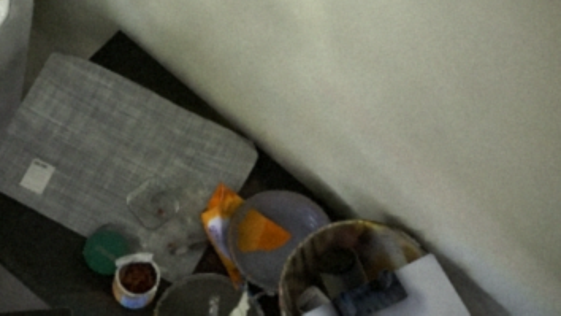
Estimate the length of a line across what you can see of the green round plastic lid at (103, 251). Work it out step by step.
Real span ≈ 8.6 cm
Edge pixels: (91, 268), (119, 233)
Span in pixels = √((119 − 91)² + (268 − 233)²) = 45 px
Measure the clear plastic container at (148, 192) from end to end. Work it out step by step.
Real span ≈ 8.9 cm
Edge pixels: (138, 184), (166, 221)
Span in pixels = √((166 − 138)² + (221 − 184)²) = 46 px
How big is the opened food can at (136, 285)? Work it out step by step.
Real span ≈ 9.9 cm
Edge pixels: (136, 254), (136, 308)
Span in pixels = 308 − 254 = 54 px
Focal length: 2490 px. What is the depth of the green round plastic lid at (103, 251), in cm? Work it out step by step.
Depth = focal length × real span / span in pixels = 2490 × 8.6 / 45 = 475.9 cm
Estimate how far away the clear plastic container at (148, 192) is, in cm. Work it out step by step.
Depth = focal length × real span / span in pixels = 2490 × 8.9 / 46 = 481.8 cm
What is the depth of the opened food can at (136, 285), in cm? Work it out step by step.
Depth = focal length × real span / span in pixels = 2490 × 9.9 / 54 = 456.5 cm
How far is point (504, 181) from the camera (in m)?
4.203
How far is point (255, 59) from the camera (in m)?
4.557
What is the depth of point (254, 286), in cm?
464.8
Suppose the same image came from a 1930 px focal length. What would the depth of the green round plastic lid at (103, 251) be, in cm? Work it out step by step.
Depth = focal length × real span / span in pixels = 1930 × 8.6 / 45 = 368.8 cm
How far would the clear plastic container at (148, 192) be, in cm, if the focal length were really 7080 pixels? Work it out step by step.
Depth = focal length × real span / span in pixels = 7080 × 8.9 / 46 = 1369.8 cm
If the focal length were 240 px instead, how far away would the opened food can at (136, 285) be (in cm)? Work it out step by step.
Depth = focal length × real span / span in pixels = 240 × 9.9 / 54 = 44.0 cm
